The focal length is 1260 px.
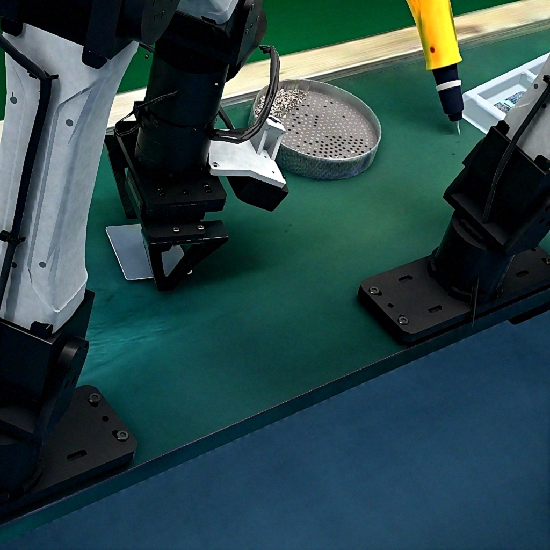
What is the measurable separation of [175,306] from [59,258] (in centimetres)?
29.6

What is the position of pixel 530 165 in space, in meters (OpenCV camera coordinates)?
(0.205, -0.088, 1.010)

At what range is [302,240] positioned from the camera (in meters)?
1.127

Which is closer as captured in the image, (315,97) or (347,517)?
(315,97)

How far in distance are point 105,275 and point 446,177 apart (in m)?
0.384

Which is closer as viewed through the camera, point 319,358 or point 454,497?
point 319,358

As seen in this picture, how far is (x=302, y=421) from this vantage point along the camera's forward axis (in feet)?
6.834

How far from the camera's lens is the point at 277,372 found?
39.41 inches

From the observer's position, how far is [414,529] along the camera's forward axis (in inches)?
77.54

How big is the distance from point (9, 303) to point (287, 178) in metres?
0.478

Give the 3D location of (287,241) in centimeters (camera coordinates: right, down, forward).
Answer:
(1.1, -3.0, 112.1)

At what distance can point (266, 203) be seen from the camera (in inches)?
40.72

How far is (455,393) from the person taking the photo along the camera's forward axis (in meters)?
2.208

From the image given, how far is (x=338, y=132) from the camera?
124.0 cm

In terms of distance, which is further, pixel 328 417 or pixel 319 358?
pixel 328 417

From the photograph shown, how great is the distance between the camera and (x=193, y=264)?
1025mm

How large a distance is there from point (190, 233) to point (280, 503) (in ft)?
3.440

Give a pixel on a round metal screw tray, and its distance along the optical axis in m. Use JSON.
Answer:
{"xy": [341, 115], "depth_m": 1.263}
